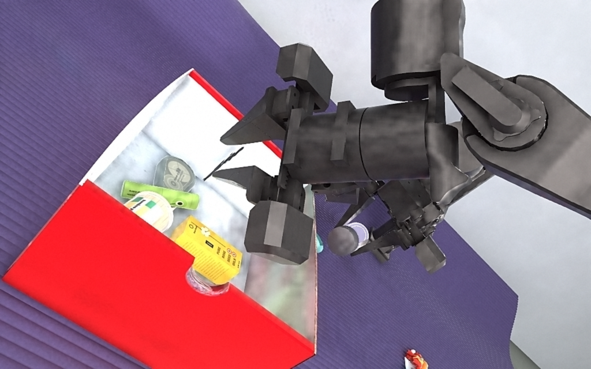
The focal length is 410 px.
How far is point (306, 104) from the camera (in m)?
0.36
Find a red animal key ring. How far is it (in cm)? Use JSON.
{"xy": [418, 362], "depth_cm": 65.2}
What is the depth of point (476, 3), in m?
0.84
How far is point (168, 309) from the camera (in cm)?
28.8
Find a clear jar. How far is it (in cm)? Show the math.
Position in the image: (346, 236)
Endpoints: (328, 247), (357, 233)
Size in pixels = sqrt((357 - 328)^2 + (247 - 233)^2) = 32 px
True size ≈ 4.1 cm
Depth = focal length * true size / size in pixels = 410 * 4.1 / 32 = 52.5 cm
